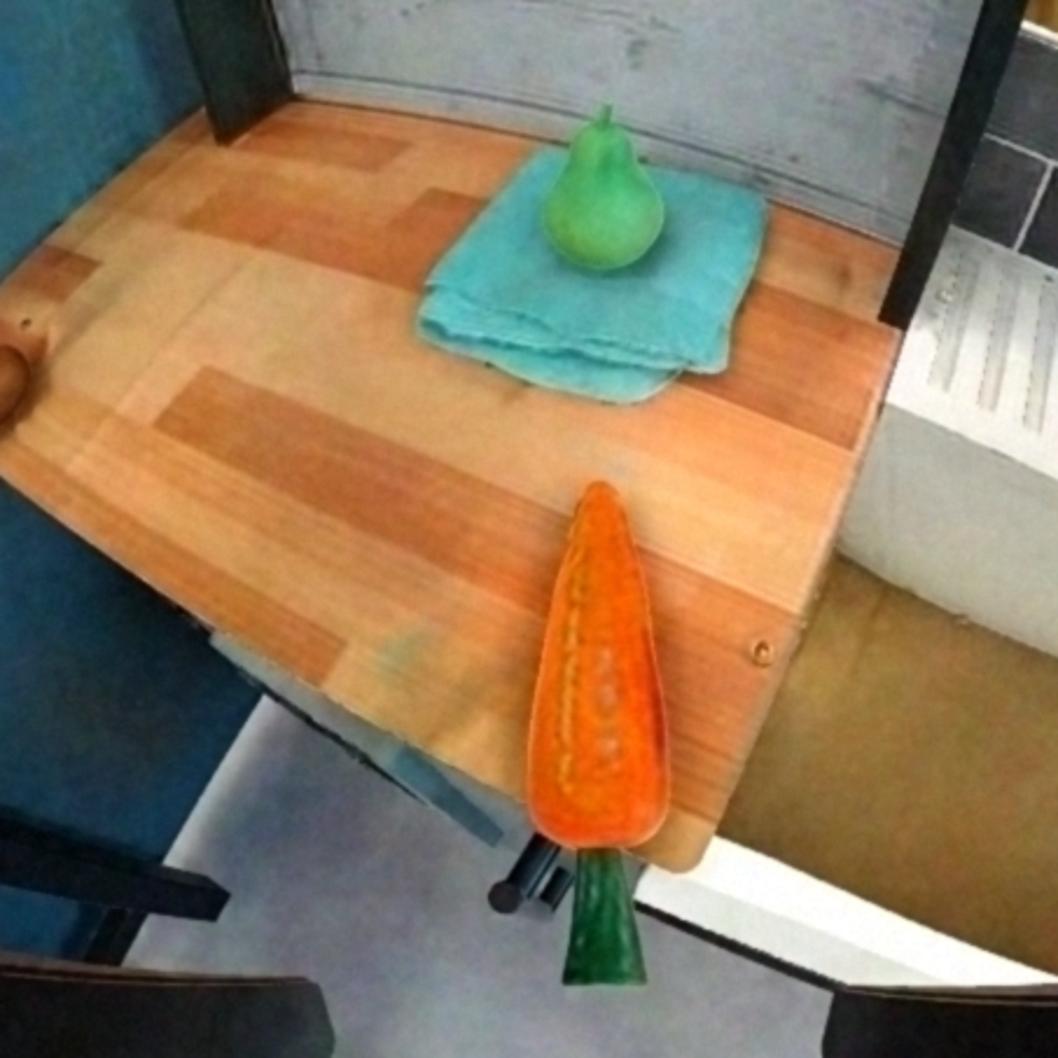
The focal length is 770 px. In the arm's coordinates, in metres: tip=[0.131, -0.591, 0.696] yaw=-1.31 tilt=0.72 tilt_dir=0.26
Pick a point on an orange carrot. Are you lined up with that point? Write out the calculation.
Orange carrot: at (594, 734)
Where the gripper would land if it went straight down: (602, 950)
Gap right in the image ≈ 0.002 m
Gap up in the image ≈ 0.053 m
Image right, in the arm's axes = (cos(yaw), sin(yaw)) = (cos(-1.31), sin(-1.31)) = (0.258, -0.966)
Image up, in the arm's axes = (-sin(yaw), cos(yaw)) = (0.966, 0.258)
Move = gap right · image right + gap up · image up = 0.002 · (0.258, -0.966) + 0.053 · (0.966, 0.258) = (0.052, 0.012) m
New position = tip + move = (0.131, -0.591) + (0.052, 0.012) = (0.183, -0.579) m
Length of the move = √(0.052² + 0.012²) = 0.053 m
Lined up (within 0.02 m)? 0.053 ≥ 0.02, so no
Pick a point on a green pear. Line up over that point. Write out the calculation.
Green pear: at (585, 220)
Where the gripper would land if it went straight down: (602, 950)
Gap right in the image ≈ -0.003 m
Gap up in the image ≈ 0.214 m
Image right, in the arm's axes = (cos(yaw), sin(yaw)) = (cos(-1.31), sin(-1.31)) = (0.258, -0.966)
Image up, in the arm's axes = (-sin(yaw), cos(yaw)) = (0.966, 0.258)
Move = gap right · image right + gap up · image up = -0.003 · (0.258, -0.966) + 0.214 · (0.966, 0.258) = (0.206, 0.058) m
New position = tip + move = (0.131, -0.591) + (0.206, 0.058) = (0.337, -0.533) m
Length of the move = √(0.206² + 0.058²) = 0.214 m
Already lined up (within 0.02 m)? 0.214 ≥ 0.02, so no
